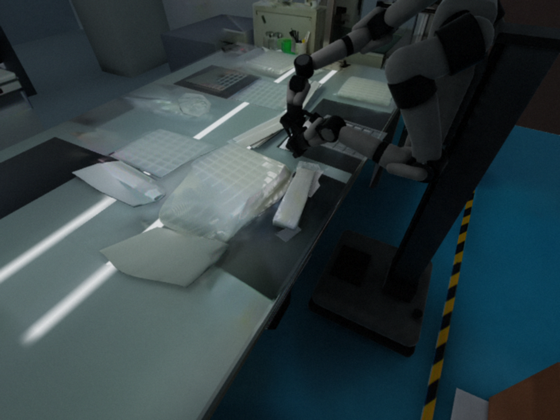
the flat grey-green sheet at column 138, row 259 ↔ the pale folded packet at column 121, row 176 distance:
381 mm
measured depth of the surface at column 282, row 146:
1129 mm
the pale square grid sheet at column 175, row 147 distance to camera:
1112 mm
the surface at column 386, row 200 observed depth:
2053 mm
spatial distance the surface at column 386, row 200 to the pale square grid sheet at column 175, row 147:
1481 mm
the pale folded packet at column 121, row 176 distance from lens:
989 mm
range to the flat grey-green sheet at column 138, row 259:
748 mm
